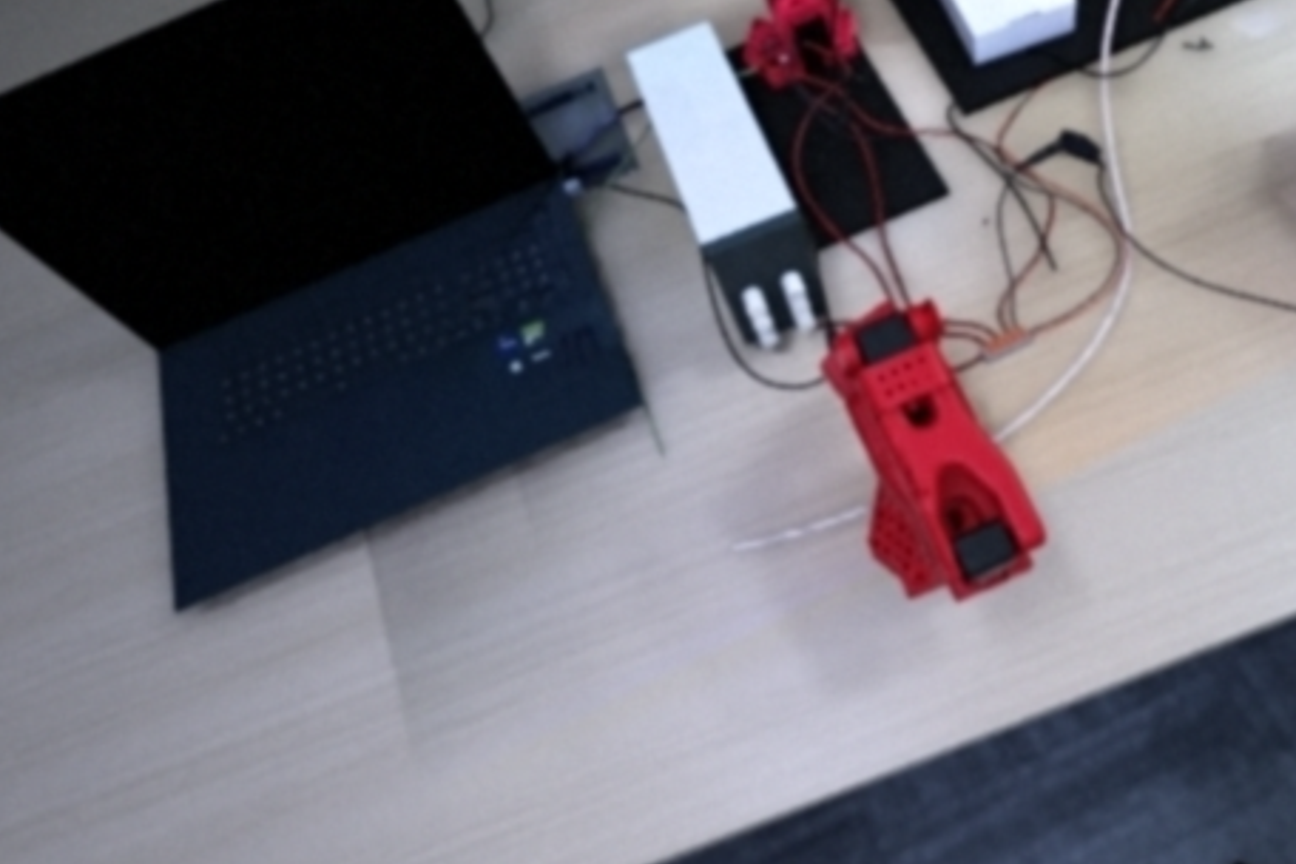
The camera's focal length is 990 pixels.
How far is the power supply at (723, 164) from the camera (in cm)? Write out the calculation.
Physical size ≈ 25.3 cm
Edges: (671, 34), (789, 329)
Size in the image = √((789 - 671)² + (329 - 34)²) = 318 px
Distance = focal length · physical size / size in the image = 990 · 25.3 / 318 = 78.8 cm
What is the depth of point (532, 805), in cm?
66.7
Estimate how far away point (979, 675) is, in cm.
65.2
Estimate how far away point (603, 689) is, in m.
0.695
